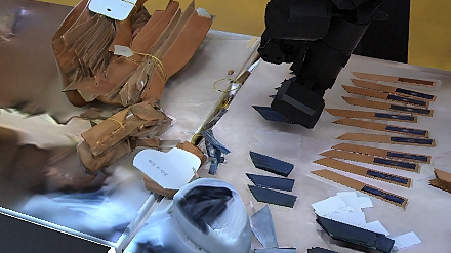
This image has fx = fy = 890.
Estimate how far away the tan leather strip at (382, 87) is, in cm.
129.4
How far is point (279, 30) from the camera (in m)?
1.10
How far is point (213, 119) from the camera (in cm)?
131.3
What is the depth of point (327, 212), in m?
1.11
